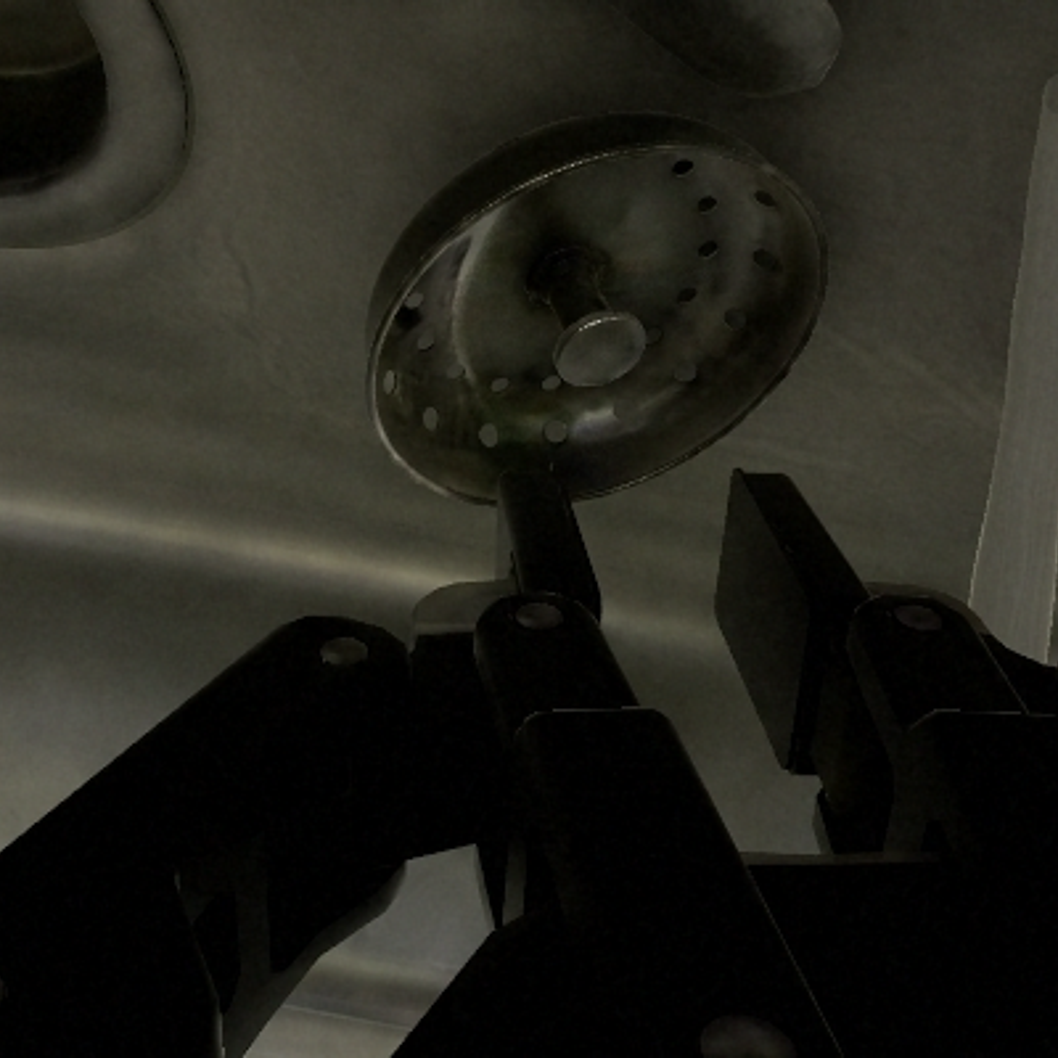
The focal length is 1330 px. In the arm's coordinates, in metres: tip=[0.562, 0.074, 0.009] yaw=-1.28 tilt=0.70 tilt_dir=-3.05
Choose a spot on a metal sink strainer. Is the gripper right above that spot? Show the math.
Metal sink strainer: at (517, 234)
Going straight down, the gripper lands at: (688, 82)
Offset right in the image ≈ -0.022 m
Offset up in the image ≈ -0.021 m
Image right, in the arm's axes = (cos(yaw), sin(yaw)) = (cos(-1.28), sin(-1.28)) = (0.287, -0.958)
Image up, in the arm's axes = (-sin(yaw), cos(yaw)) = (0.958, 0.287)
Move = offset right × image right + offset up × image up = -0.022 × (0.287, -0.958) + (-0.021) × (0.958, 0.287) = (-0.026, 0.015) m
Goal = tip + move = (0.562, 0.074) + (-0.026, 0.015) = (0.536, 0.089) m
Length of the move = √((-0.026)² + 0.015²) = 0.030 m
Lined up (within 0.02 m)? 0.030 ≥ 0.02, so no
